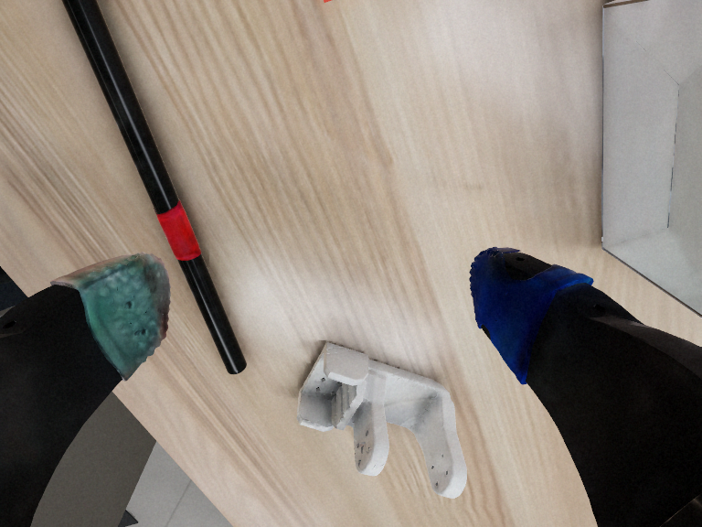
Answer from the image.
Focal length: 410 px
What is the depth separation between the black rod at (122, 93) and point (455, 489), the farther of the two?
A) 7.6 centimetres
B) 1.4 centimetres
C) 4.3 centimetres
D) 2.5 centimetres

C

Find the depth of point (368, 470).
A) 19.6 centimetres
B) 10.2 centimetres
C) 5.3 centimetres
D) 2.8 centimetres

A

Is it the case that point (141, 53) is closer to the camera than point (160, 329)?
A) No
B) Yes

A

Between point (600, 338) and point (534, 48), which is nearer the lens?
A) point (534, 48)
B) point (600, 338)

B

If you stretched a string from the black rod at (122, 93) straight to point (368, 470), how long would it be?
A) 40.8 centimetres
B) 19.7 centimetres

B

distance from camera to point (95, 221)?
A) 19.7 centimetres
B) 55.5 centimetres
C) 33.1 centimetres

A

